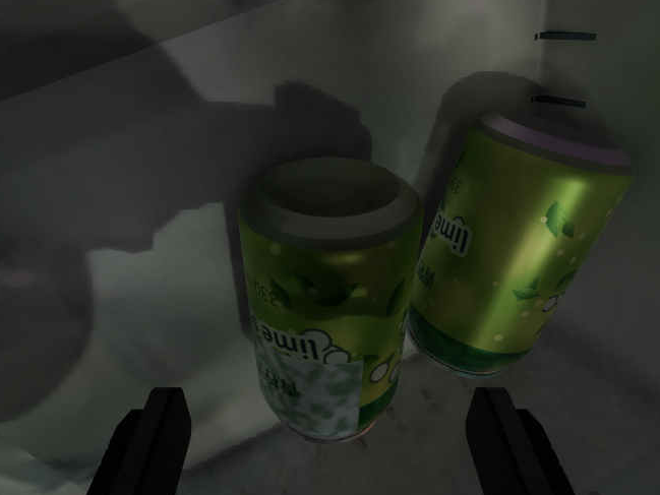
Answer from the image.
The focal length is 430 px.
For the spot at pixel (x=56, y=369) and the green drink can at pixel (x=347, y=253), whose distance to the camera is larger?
The spot at pixel (x=56, y=369)
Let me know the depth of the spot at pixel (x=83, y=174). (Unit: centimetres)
Roughly 14.8 cm
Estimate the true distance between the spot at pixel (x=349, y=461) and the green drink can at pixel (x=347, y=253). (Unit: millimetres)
Roughly 173 mm
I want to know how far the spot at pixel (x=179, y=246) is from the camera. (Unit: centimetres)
Roughly 17.7 cm
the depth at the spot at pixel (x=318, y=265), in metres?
Roughly 0.128 m
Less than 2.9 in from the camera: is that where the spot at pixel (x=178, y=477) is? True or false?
False
